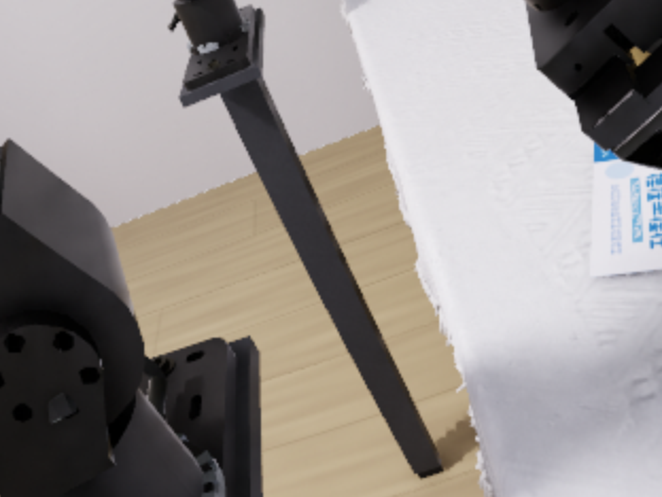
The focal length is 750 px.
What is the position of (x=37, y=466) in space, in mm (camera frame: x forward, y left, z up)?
(208, 88, -66)

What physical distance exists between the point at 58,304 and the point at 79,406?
0.031 meters

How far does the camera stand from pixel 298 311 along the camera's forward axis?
1.667 metres

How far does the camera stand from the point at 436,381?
53.00 inches

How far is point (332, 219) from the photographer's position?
191.5 cm

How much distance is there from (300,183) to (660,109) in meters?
0.687

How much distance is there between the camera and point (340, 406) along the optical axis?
54.62 inches

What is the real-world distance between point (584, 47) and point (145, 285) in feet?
6.250

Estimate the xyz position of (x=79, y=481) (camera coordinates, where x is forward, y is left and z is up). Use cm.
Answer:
(21.6, 7.8, -7.2)

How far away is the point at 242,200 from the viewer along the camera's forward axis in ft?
7.150

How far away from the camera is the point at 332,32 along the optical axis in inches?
81.32

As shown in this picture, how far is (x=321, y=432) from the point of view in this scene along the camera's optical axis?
135.4 centimetres

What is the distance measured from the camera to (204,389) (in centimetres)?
33.4

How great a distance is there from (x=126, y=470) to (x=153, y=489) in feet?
0.049

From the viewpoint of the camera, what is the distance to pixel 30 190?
0.214 m

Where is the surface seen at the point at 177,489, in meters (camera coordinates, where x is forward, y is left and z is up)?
(0.258, 0.056, -0.087)

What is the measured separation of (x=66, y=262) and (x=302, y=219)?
0.697m
